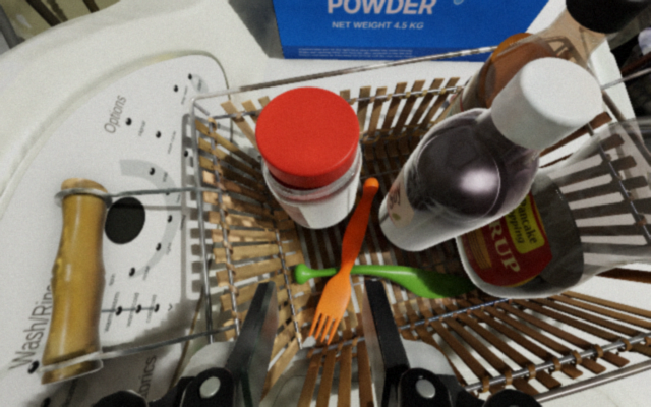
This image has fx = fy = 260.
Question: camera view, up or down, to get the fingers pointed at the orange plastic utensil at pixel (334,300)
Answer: Down.

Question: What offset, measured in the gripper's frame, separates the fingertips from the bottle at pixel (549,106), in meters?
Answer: Right 0.078 m, up 0.076 m and forward 0.007 m.

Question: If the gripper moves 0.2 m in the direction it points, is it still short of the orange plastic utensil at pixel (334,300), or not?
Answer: No.

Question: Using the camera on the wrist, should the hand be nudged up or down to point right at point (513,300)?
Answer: Down.

